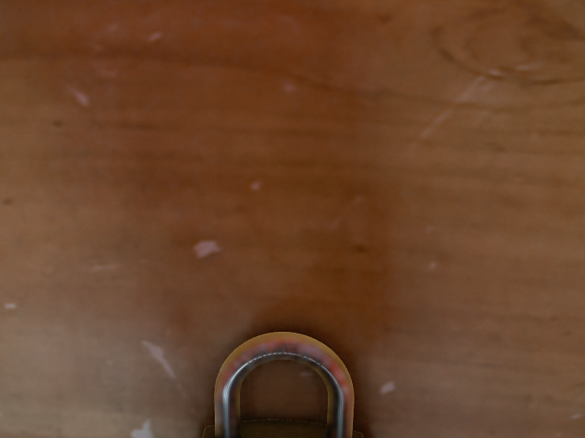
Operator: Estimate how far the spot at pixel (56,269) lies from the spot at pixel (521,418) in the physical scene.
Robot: My estimate is 0.099 metres.
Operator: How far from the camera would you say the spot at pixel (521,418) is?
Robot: The spot at pixel (521,418) sits about 0.093 metres away.
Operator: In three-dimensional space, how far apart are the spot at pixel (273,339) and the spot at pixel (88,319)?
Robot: It's about 0.039 metres.
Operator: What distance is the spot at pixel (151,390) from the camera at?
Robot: The camera is 0.091 metres from the spot at pixel (151,390).
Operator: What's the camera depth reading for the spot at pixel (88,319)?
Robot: It's about 0.087 metres away.
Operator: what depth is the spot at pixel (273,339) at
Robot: I'd say 0.078 metres.
